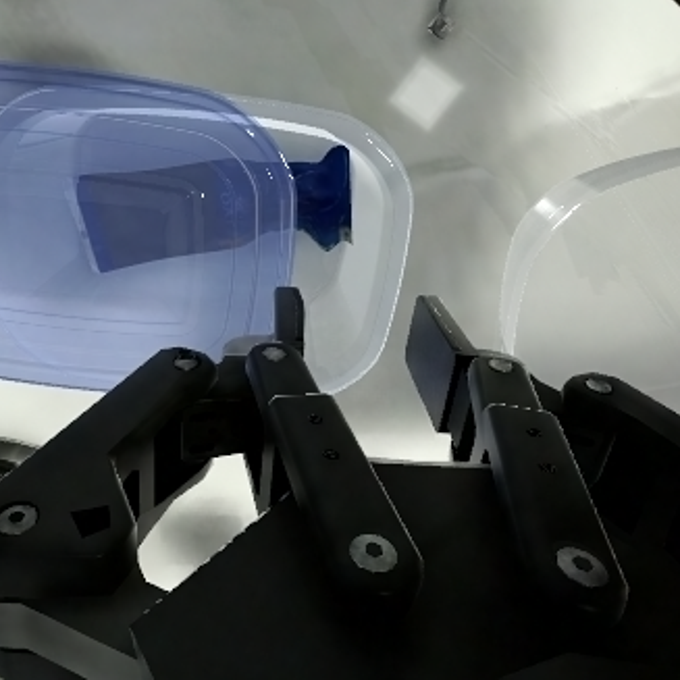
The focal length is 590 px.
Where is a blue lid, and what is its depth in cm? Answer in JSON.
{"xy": [21, 167], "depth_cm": 19.7}
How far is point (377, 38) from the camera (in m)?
0.24
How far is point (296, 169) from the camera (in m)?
0.24
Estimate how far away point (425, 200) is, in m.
0.27
